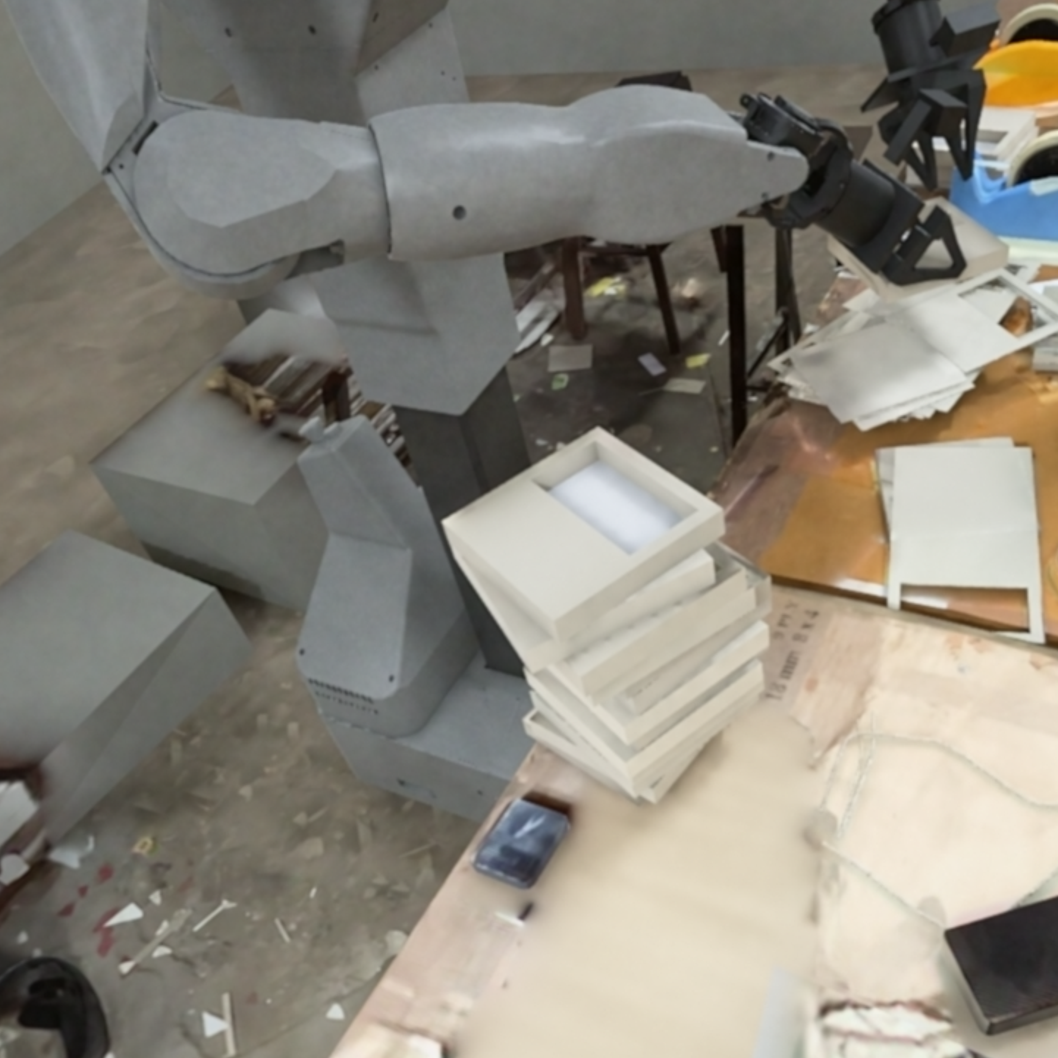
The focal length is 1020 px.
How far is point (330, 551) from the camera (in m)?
1.664
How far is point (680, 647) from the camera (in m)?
0.614
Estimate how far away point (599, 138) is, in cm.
74.8
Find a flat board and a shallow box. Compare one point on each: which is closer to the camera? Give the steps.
Flat board: pixel (992, 533), depth ≈ 87.5 cm
Shallow box: pixel (567, 545), depth ≈ 58.6 cm
Comparison: 58.6 < 87.5
Closer: shallow box
